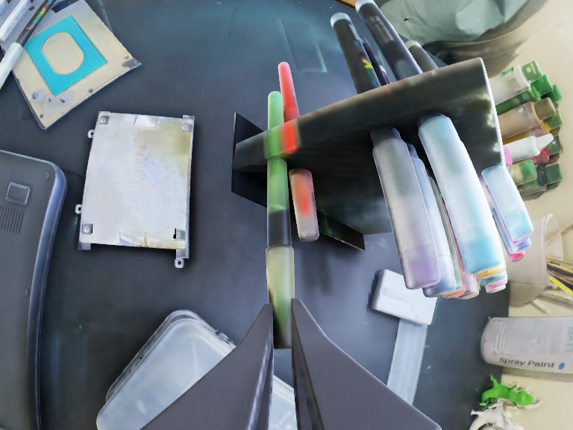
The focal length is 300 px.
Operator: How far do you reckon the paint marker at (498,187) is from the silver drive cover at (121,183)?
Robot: 21.3 cm
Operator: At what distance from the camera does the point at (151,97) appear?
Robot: 20.1 cm
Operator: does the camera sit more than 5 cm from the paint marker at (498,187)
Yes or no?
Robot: yes
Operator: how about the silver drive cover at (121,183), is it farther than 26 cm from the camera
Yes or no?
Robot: no
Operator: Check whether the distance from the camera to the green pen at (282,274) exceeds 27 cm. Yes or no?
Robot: no
